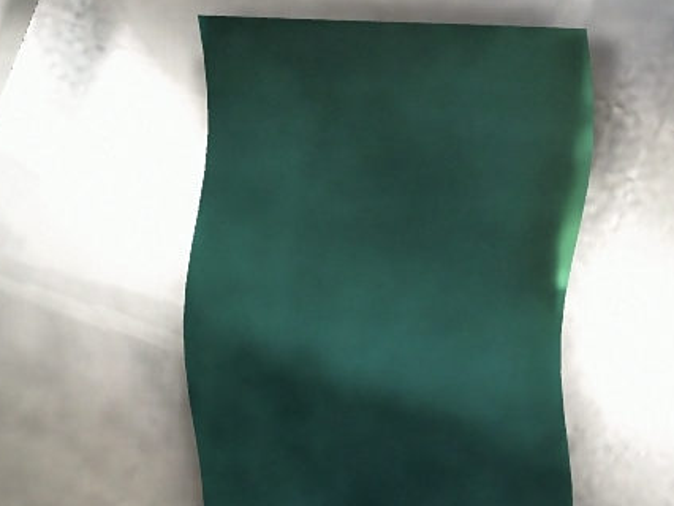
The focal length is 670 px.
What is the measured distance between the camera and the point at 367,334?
128 millimetres

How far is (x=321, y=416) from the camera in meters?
0.132

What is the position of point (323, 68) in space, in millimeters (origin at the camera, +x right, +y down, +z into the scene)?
(-2, -34, 121)

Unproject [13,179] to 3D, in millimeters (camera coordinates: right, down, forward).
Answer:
(-64, -15, 145)

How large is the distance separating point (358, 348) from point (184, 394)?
42 millimetres

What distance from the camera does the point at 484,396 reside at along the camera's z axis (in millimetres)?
127

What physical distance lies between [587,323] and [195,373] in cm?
7.9

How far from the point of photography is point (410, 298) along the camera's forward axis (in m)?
0.126

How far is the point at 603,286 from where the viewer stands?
0.136 meters

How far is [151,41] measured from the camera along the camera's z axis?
13.8cm

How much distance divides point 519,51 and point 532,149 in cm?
1.8

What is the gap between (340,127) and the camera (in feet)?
0.402

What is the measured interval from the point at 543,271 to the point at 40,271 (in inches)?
3.99

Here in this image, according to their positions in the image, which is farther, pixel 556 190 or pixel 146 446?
pixel 146 446

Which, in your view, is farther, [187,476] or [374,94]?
[187,476]

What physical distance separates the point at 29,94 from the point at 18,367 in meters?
0.056

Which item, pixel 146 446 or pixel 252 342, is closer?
pixel 252 342

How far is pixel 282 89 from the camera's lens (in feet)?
0.403

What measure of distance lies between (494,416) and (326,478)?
1.33 inches

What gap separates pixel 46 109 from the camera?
5.59 inches

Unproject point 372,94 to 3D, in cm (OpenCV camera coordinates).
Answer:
(0.7, -2.9, 12.1)
